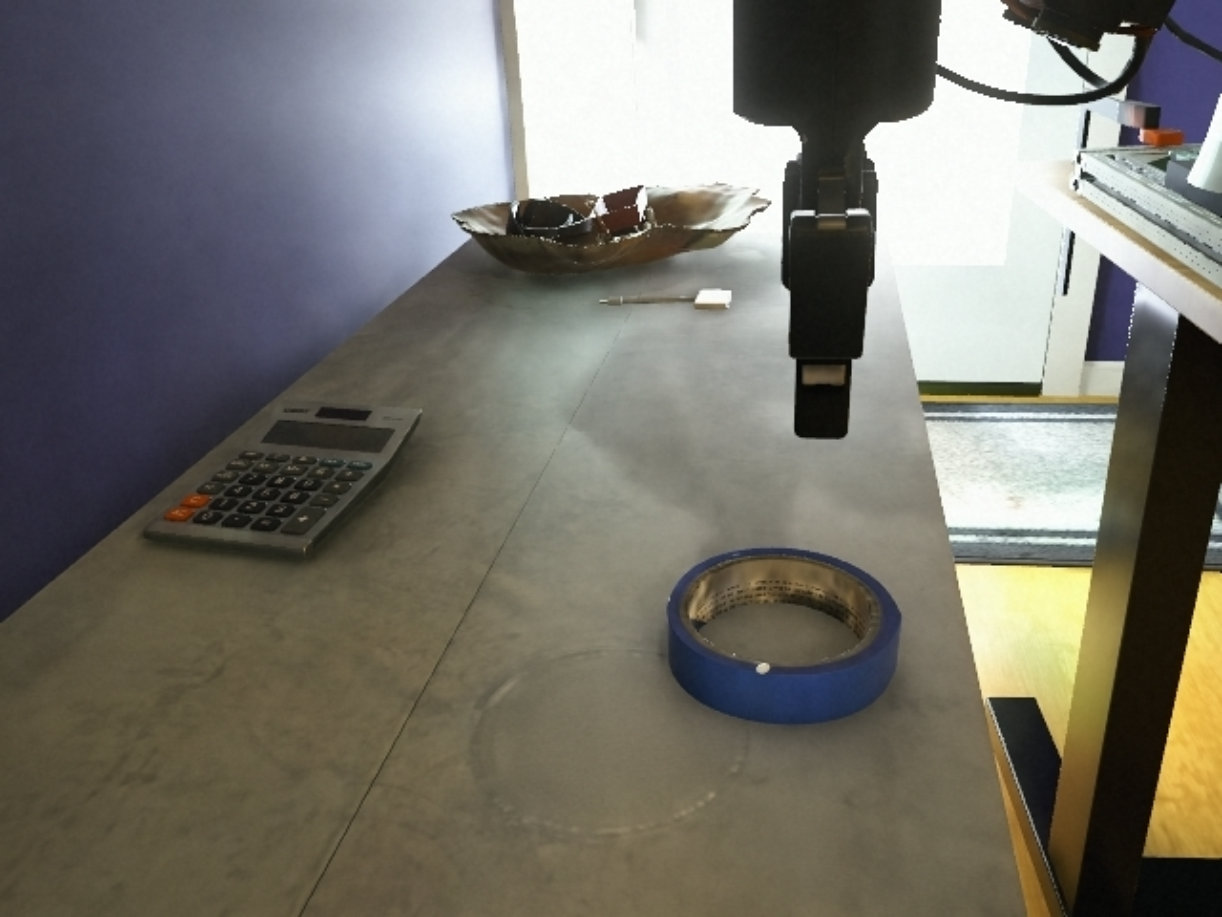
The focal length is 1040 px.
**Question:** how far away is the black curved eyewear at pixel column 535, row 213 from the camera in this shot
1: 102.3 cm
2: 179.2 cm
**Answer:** 1

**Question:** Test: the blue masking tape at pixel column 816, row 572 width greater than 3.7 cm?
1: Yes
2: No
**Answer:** 1

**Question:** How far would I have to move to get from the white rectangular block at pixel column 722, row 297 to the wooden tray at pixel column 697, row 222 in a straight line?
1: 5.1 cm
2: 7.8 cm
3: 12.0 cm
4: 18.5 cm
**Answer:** 4

